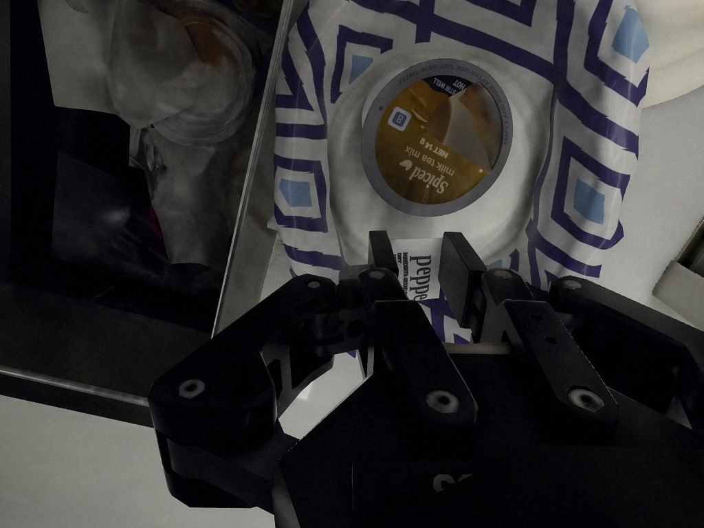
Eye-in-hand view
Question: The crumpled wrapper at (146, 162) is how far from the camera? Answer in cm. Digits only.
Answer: 38.8

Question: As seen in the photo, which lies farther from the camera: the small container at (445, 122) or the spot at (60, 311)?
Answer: spot at (60, 311)

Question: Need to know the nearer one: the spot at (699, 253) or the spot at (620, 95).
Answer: spot at (620, 95)

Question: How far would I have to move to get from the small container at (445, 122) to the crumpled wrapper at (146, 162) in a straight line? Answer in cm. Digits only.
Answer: 30.6

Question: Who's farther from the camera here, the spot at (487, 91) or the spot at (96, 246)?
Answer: spot at (96, 246)

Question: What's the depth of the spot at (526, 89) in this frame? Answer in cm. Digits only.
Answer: 17.2

